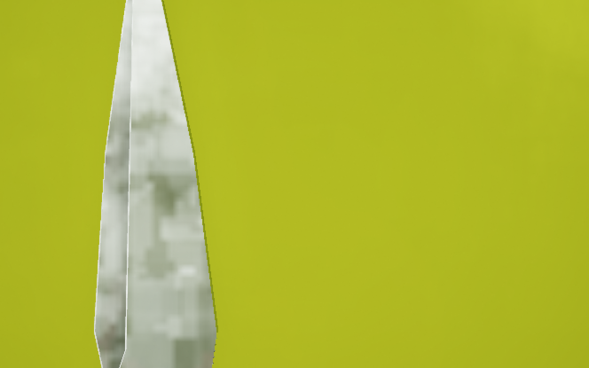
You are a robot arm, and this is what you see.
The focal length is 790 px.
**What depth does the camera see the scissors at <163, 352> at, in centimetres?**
9.2cm

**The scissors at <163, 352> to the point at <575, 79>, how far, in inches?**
2.3in

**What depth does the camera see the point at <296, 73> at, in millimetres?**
93mm

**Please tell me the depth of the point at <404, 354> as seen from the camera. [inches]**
3.9in

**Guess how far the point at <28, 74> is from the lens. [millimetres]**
91mm

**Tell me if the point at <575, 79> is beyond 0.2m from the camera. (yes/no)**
no

